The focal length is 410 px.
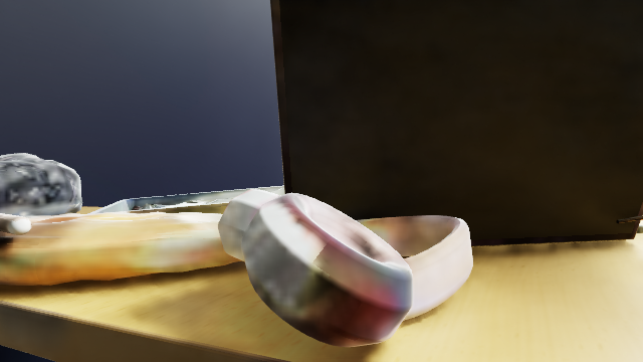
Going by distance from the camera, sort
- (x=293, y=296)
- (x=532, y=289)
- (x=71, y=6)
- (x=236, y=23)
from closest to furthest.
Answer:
(x=293, y=296) < (x=532, y=289) < (x=71, y=6) < (x=236, y=23)

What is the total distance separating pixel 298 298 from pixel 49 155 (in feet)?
2.997

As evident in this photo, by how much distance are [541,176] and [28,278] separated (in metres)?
0.376

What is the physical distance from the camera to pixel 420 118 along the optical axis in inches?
11.79

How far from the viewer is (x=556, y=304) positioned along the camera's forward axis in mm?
220

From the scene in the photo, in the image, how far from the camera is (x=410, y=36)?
0.275 m

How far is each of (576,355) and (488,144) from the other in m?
0.180

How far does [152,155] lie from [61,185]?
0.622 metres

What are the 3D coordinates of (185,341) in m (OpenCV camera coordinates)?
(-0.063, 0.074, 0.190)

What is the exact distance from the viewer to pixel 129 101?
1.037 metres

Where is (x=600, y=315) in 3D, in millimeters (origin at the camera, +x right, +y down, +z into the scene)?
(138, 66, 203)

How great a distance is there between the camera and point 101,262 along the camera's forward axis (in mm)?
271

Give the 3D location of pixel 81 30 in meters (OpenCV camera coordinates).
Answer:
(-0.543, -0.340, 0.928)

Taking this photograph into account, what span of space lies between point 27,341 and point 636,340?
318mm

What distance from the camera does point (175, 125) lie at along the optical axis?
117.5 centimetres

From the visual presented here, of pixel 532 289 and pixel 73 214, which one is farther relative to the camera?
pixel 73 214

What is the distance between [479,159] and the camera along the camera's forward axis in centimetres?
31.7

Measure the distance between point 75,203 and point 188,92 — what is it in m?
0.756

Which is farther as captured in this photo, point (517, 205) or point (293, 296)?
point (517, 205)

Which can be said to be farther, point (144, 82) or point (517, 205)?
point (144, 82)

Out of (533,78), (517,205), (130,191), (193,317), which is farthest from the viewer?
(130,191)

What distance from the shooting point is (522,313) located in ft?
0.685

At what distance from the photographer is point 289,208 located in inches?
6.60
